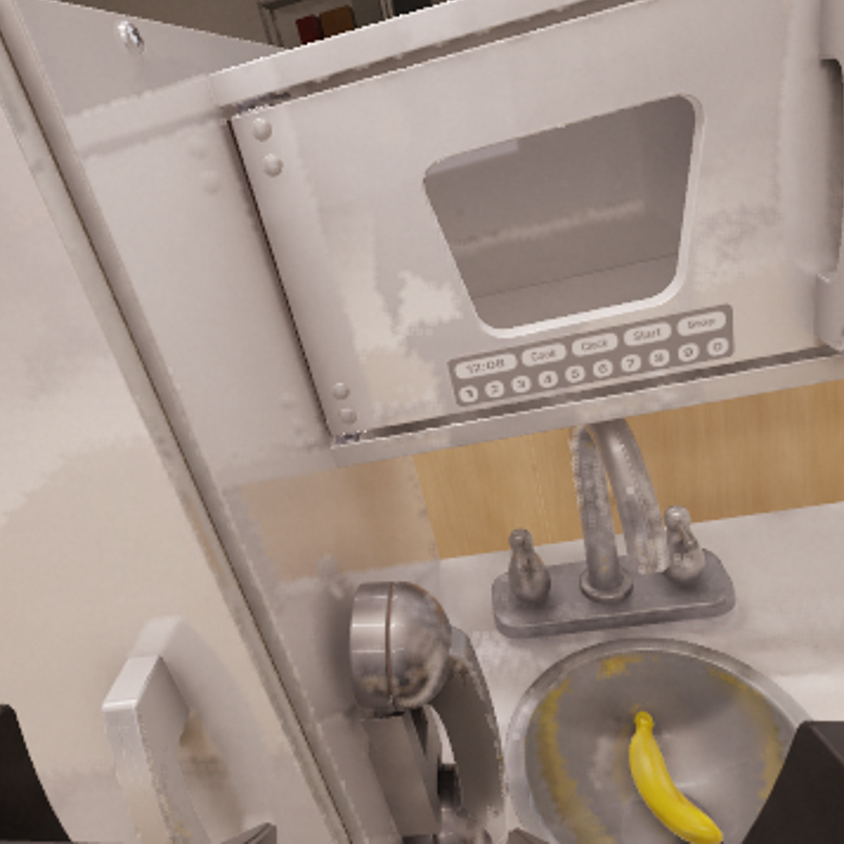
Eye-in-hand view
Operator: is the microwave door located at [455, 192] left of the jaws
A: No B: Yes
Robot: A
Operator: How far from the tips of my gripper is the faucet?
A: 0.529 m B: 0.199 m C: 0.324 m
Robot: C
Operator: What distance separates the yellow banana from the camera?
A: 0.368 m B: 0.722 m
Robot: A
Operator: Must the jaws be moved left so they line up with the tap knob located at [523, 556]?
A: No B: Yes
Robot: A
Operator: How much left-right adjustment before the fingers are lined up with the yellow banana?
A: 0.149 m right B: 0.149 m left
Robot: A
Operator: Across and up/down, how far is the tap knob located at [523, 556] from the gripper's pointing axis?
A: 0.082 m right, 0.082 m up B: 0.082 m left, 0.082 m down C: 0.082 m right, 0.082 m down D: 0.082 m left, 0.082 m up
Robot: C
